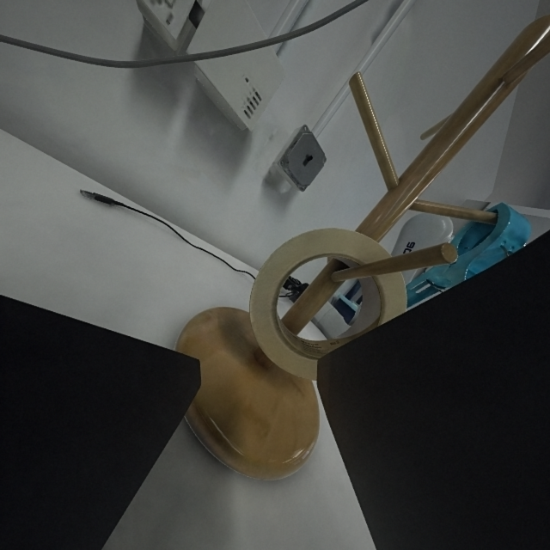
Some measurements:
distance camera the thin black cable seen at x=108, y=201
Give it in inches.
10.2

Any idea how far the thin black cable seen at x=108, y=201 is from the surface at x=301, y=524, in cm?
42.1

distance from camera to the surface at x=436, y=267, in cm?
15.7

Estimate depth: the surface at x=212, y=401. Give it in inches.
4.1

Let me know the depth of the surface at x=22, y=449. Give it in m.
0.020

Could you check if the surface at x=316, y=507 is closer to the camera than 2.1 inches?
no

